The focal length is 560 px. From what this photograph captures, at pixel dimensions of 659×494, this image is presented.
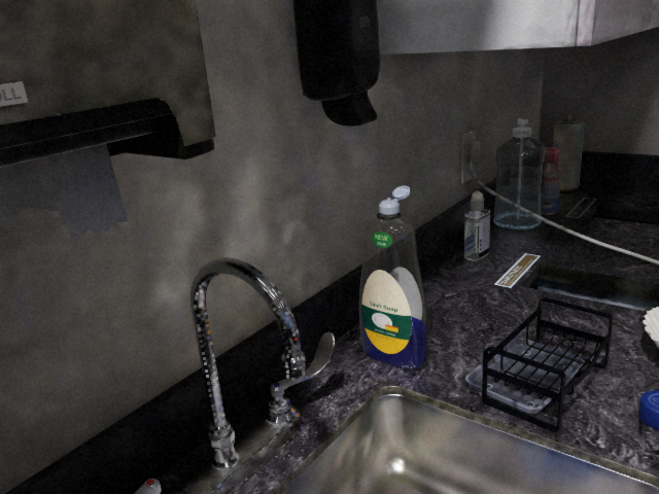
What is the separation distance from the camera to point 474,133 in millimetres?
1334

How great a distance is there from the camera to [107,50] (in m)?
0.346

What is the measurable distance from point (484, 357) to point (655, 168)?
113.3 cm

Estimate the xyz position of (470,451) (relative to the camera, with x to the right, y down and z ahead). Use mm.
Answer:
(198, 288, 794)

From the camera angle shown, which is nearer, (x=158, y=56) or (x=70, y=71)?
(x=70, y=71)

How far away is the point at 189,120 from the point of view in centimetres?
40.9

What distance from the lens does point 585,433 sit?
2.345 feet

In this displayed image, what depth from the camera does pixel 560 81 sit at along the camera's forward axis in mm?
1659

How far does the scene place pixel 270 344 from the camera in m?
0.831

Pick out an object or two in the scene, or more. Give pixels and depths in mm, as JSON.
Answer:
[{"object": "clear dish soap bottle", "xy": [401, 308], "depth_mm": 830}, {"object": "small clear bottle", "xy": [472, 239], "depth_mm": 1218}, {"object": "faucet handle", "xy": [327, 343], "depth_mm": 774}, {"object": "black wire rack", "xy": [538, 365], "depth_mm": 707}, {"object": "light grey cable", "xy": [473, 155], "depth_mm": 1317}]

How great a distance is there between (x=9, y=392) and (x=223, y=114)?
1.289ft

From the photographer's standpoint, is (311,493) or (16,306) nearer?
(16,306)

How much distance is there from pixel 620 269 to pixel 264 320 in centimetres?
75.9

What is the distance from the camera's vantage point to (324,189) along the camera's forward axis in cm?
90.9

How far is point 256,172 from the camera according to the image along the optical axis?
2.551 ft

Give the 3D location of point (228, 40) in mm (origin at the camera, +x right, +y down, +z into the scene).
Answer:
(-126, -256, 699)

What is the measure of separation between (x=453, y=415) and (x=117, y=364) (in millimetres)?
453

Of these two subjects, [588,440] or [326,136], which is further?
[326,136]
